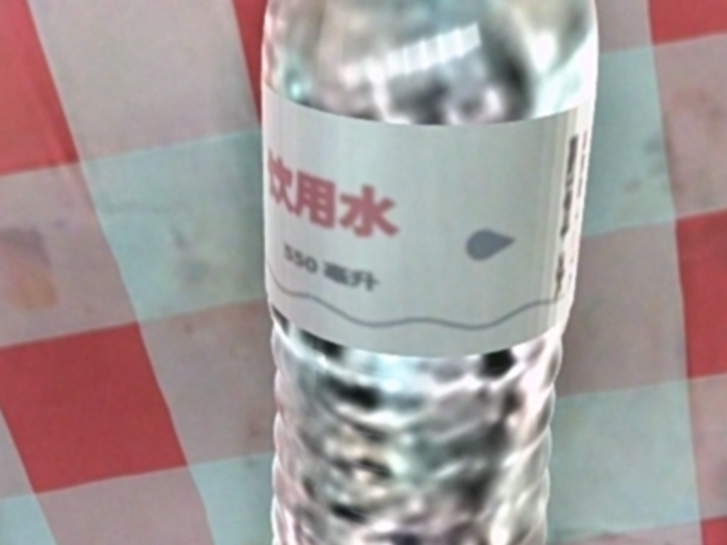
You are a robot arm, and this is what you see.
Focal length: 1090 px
1. Compute the depth of point (420,401) in camera coordinates. Answer in inches.
7.3 inches
2. Find the distance between the water bottle at (401,310) and point (420,401). Answer in inches.
0.7 inches
3. For this image, determine the depth of point (339,360). Answer in inches.
7.3 inches
4. Point (9,301) is how far from the camera in inches?
9.5 inches
